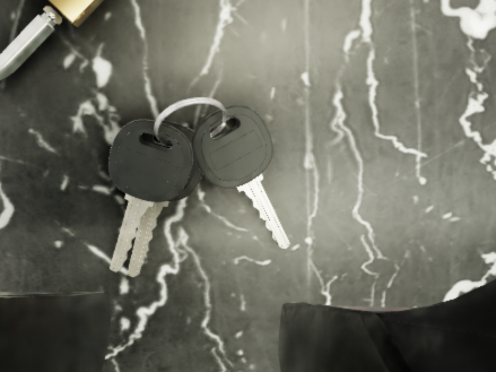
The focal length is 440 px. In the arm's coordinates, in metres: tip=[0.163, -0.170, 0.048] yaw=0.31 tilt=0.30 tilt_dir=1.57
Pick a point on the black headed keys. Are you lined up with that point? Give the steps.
Black headed keys: pixel (179, 170)
Going straight down, the gripper lands at: (183, 222)
Offset right in the image: about -0.002 m
Offset up in the image: about 0.021 m
Image right, in the arm's axes = (cos(yaw), sin(yaw)) = (cos(0.31), sin(0.31)) = (0.952, 0.305)
Image up, in the arm's axes = (-sin(yaw), cos(yaw)) = (-0.305, 0.952)
Move = offset right * image right + offset up * image up = -0.002 * (0.952, 0.305) + 0.021 * (-0.305, 0.952) = (-0.008, 0.019) m
Target = tip + move = (0.163, -0.170) + (-0.008, 0.019) = (0.155, -0.151) m
Length of the move = sqrt((-0.008)^2 + 0.019^2) = 0.021 m
Lined up (within 0.02 m)? 0.021 >= 0.02, so no
